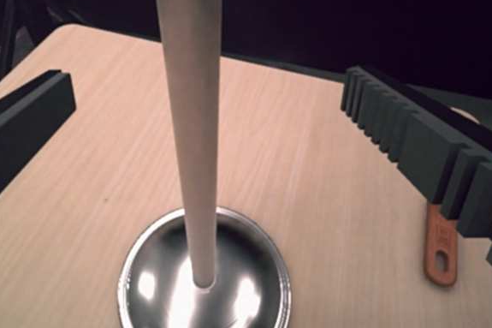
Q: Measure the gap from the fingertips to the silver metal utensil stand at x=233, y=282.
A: about 23 cm
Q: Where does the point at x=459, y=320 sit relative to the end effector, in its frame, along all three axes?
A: 21 cm to the right, 23 cm down, 10 cm forward
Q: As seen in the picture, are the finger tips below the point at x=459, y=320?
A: no
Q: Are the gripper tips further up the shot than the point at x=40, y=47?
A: no
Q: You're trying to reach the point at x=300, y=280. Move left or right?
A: right
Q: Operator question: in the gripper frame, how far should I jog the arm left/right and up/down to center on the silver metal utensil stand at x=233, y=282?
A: 2 cm to the right, 21 cm down
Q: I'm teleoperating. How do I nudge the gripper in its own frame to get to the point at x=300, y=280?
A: 8 cm to the right, 22 cm down, 12 cm forward
